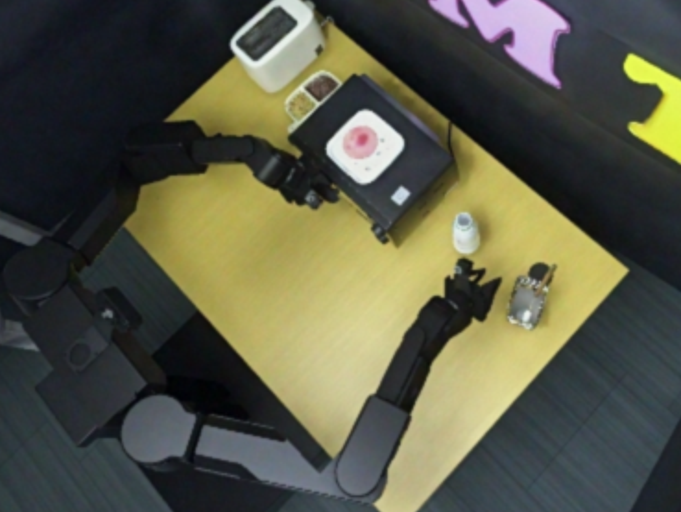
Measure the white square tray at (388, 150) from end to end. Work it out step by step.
Actual span ≈ 14.5 cm
Edges: (343, 168), (387, 124)
Span in the image = √((387 - 343)² + (168 - 124)²) = 62 px
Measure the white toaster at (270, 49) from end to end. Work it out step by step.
Actual span ≈ 23.3 cm
Edges: (246, 71), (313, 12)
Span in the image = √((313 - 246)² + (71 - 12)²) = 89 px
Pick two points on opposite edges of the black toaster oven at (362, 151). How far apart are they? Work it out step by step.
Actual span ≈ 37.3 cm
Edges: (316, 109), (431, 214)
Span in the image = √((431 - 316)² + (214 - 109)²) = 156 px
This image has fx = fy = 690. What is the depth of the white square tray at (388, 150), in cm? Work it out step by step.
Distance = focal length · actual span / span in the image = 690 · 14.5 / 62 = 161.4 cm
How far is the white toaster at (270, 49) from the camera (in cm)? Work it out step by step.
Distance = focal length · actual span / span in the image = 690 · 23.3 / 89 = 180.6 cm
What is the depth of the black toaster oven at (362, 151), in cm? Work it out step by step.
Distance = focal length · actual span / span in the image = 690 · 37.3 / 156 = 165.0 cm
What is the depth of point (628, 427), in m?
2.224
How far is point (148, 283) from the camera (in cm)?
257.2
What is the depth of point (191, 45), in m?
2.524
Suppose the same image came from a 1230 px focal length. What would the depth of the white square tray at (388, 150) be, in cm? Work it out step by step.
Distance = focal length · actual span / span in the image = 1230 · 14.5 / 62 = 287.7 cm
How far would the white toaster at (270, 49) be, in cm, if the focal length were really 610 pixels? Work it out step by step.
Distance = focal length · actual span / span in the image = 610 · 23.3 / 89 = 159.7 cm
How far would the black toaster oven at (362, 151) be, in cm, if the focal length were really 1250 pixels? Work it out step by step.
Distance = focal length · actual span / span in the image = 1250 · 37.3 / 156 = 298.9 cm
